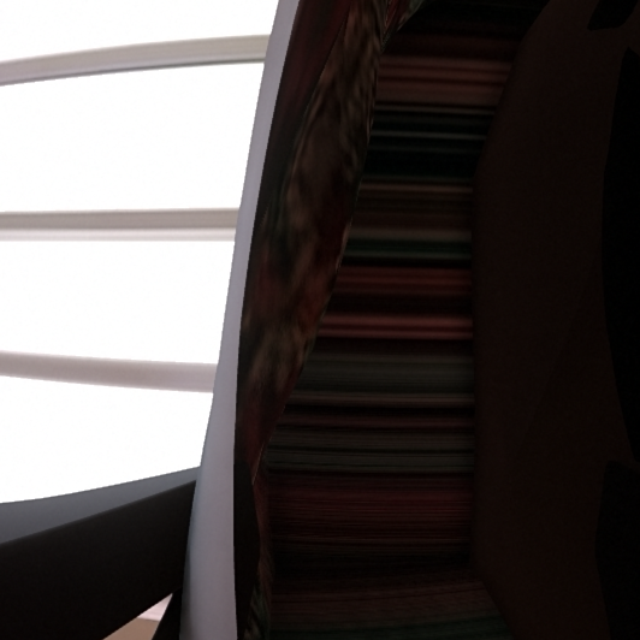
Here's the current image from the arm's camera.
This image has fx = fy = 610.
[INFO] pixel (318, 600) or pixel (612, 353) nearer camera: pixel (612, 353)
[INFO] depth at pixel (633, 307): 8.0cm
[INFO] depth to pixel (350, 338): 18.5cm
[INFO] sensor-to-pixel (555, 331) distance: 12.1cm
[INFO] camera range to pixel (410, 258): 18.2cm
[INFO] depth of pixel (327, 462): 18.8cm
